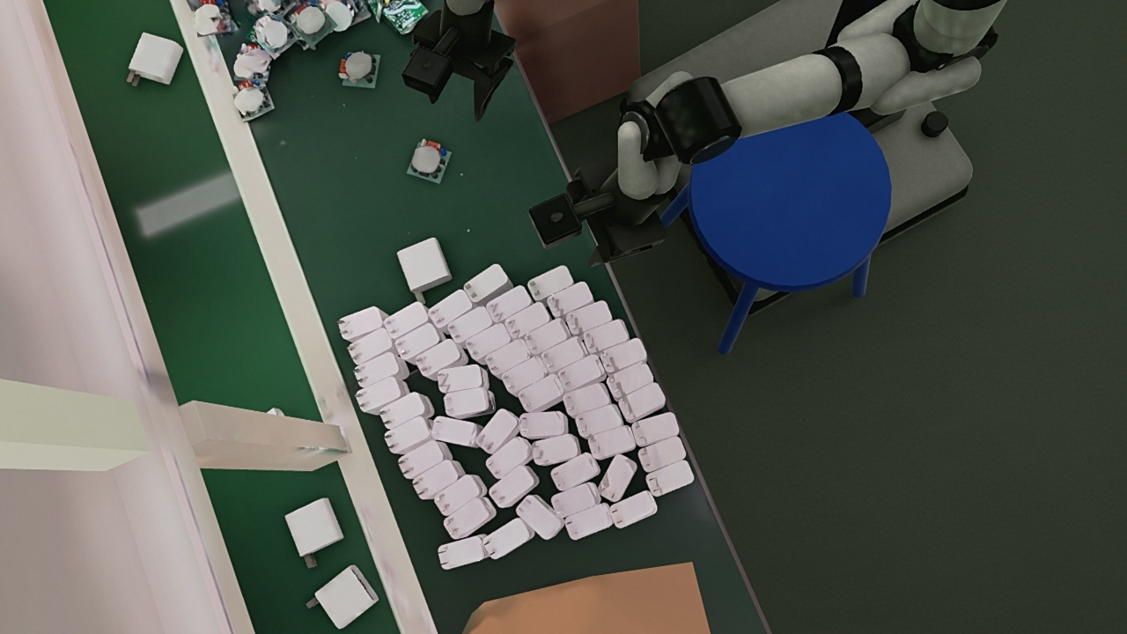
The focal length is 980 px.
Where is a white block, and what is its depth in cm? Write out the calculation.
Location: (476, 322)
Edge pixels: (453, 338), (490, 316)
Apparent size = √((490 - 453)² + (338 - 316)²) = 43 px
True size ≈ 5.1 cm
Distance from the camera = focal length · true size / apparent size = 980 · 5.1 / 43 = 116.2 cm
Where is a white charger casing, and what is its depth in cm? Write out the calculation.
Location: (558, 278)
Edge pixels: (532, 296), (571, 277)
Apparent size = √((571 - 532)² + (296 - 277)²) = 43 px
True size ≈ 5.0 cm
Distance from the camera = focal length · true size / apparent size = 980 · 5.0 / 43 = 114.0 cm
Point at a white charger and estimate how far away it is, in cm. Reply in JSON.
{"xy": [147, 60], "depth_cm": 127.7}
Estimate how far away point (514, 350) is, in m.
1.138
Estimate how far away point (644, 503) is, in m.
1.095
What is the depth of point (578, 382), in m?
1.125
